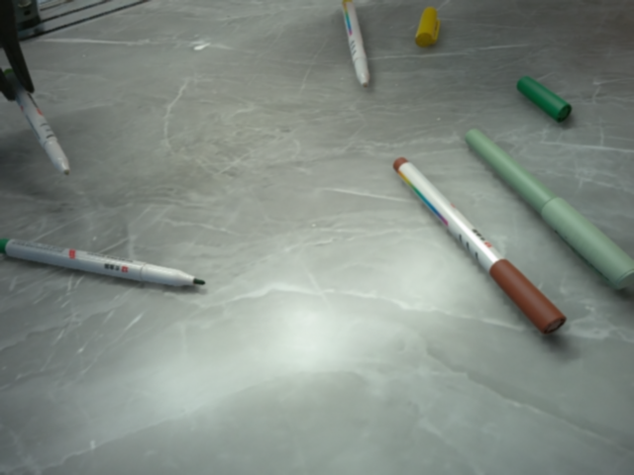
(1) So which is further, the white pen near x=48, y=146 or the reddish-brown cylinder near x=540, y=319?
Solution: The white pen
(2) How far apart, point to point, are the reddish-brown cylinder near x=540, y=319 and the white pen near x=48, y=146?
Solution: Approximately 29.4 centimeters
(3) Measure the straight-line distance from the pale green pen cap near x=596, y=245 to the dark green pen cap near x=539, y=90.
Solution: Approximately 14.0 centimeters
